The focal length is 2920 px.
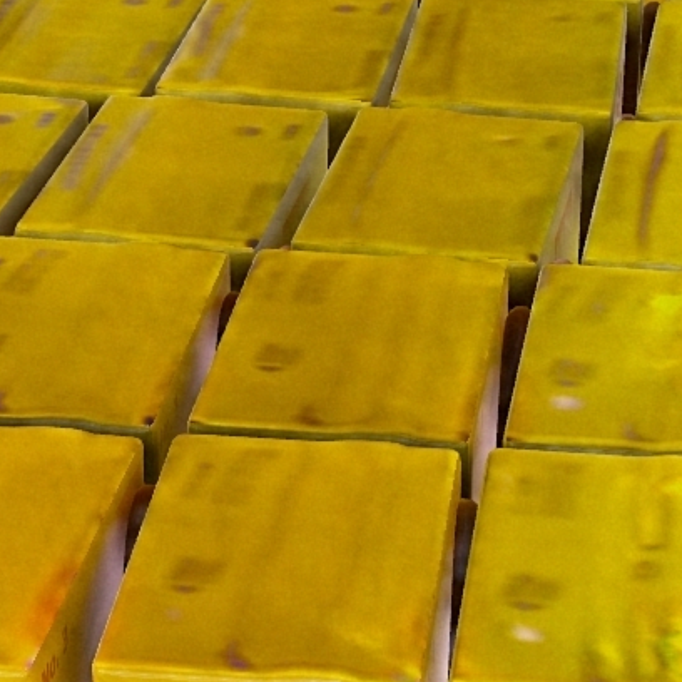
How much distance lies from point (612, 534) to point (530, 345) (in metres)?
0.059

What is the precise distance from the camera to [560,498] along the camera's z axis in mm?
395

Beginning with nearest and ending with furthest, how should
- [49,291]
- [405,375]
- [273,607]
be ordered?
[273,607] → [405,375] → [49,291]

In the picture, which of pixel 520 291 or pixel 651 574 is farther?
pixel 520 291

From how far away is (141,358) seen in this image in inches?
17.07

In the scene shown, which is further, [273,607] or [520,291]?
[520,291]

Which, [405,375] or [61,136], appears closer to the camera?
[405,375]

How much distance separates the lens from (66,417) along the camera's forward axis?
0.416 metres

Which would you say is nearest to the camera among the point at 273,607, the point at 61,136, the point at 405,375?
the point at 273,607

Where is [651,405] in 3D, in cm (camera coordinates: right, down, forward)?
(4.5, 0.9, 42.1)

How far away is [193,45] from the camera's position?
0.557 metres

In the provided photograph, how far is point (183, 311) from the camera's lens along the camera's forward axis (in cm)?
44.9

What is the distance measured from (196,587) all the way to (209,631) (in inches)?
0.43

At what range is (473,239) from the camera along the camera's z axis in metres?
0.474

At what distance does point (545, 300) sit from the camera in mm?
453

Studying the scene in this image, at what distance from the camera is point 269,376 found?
1.405ft

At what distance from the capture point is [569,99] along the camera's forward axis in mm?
533

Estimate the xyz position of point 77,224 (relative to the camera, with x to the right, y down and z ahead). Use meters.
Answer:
(-0.043, -0.019, 0.477)

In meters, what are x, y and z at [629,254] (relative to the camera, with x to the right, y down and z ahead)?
(0.046, -0.014, 0.469)

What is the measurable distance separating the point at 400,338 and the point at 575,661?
3.66 inches

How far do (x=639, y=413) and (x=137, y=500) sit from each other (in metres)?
0.073

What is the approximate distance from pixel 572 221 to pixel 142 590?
0.541 feet
